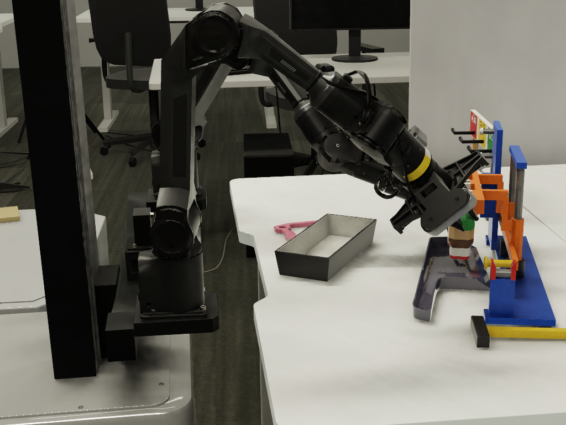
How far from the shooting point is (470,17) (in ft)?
7.48

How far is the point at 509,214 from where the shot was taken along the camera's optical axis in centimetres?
166.3

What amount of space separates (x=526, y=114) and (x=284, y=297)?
106.9 cm

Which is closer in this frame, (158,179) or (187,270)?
(187,270)

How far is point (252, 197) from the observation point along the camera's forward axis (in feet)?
6.96

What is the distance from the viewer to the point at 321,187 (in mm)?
2187

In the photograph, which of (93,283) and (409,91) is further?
(409,91)

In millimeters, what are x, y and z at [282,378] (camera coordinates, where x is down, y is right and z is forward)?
(219, -1, 1278)

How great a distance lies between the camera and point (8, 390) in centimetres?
162.2

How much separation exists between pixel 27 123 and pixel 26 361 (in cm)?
46.0

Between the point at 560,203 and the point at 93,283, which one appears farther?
the point at 560,203

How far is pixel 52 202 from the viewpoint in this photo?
5.112 ft

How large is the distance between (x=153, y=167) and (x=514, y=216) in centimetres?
75.2

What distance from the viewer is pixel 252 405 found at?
9.067 ft

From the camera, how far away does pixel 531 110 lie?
2.36 metres

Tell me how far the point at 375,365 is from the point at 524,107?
4.042 ft

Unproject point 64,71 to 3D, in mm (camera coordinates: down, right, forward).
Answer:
(-218, -339, 1499)
